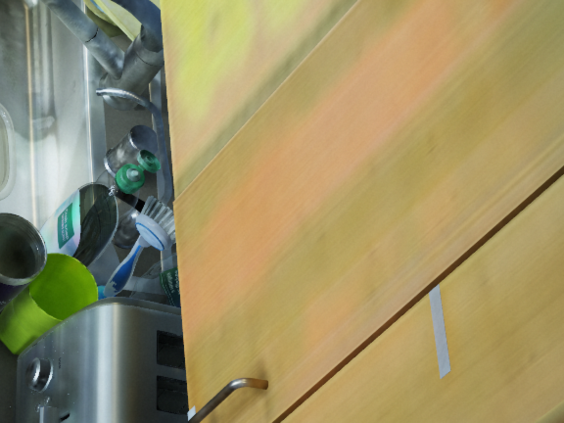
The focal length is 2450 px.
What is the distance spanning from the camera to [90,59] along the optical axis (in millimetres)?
3024

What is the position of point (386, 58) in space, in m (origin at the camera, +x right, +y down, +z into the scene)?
(0.086, -0.127, 2.030)

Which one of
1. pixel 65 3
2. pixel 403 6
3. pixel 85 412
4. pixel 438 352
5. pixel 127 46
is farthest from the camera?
pixel 127 46

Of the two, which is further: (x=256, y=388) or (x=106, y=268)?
(x=106, y=268)

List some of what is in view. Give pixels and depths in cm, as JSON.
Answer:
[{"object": "bottle", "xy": [95, 220], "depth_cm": 270.9}]

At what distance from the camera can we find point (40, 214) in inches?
119.08

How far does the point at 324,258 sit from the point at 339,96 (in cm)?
14.0

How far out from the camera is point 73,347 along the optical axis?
260.7 centimetres

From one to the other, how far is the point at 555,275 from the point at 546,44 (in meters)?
0.18

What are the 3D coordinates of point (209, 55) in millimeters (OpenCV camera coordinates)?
(-70, -150, 2350)

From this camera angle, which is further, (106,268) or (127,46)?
(127,46)

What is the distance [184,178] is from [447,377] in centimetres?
55.9

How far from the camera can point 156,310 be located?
2.62 m

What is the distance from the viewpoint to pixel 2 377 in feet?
8.98

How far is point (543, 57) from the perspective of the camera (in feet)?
5.95

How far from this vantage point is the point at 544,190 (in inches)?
70.68

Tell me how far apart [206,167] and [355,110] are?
11.12 inches

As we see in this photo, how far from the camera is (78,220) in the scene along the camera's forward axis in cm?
272.7
